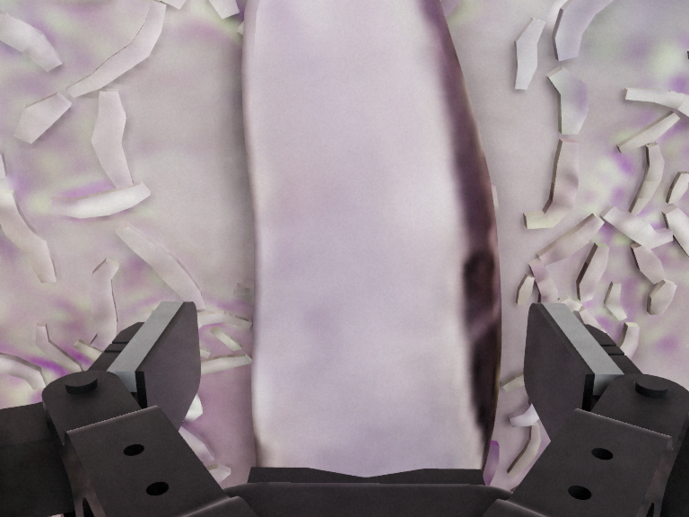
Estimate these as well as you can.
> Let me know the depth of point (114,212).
15.3 centimetres.
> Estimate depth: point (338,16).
11.8 centimetres.
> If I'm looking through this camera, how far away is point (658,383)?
10.3 centimetres.
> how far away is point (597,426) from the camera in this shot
8.5 centimetres.
